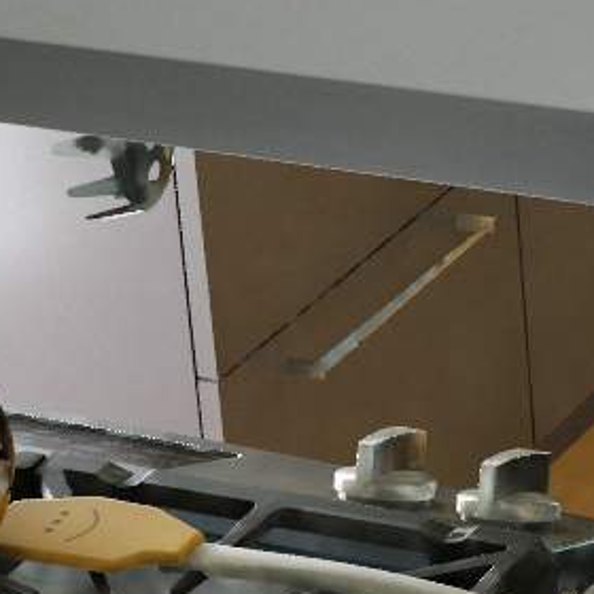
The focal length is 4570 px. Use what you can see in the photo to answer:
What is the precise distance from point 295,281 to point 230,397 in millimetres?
126

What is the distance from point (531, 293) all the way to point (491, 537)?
1896 mm

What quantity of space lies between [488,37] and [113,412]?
2.291 meters

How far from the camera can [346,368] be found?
3763 millimetres

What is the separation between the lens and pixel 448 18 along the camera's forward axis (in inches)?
54.46

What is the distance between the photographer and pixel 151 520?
2.186 meters

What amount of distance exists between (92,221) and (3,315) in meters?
0.135

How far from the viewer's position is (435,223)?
152.29 inches

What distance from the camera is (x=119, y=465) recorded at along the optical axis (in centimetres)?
230.3

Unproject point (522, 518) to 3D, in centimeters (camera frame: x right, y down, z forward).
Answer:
(10.9, 10.7, 221.3)

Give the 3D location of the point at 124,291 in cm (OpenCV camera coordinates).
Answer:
(-13.6, -0.4, 358.5)

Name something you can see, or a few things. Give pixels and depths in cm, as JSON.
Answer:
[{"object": "range knob", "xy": [529, 499], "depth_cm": 222.1}, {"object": "spatula", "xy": [62, 531], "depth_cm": 218.4}]

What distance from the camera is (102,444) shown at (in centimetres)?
239.4

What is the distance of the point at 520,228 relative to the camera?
13.163 ft

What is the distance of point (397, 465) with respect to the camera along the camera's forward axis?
2267 millimetres
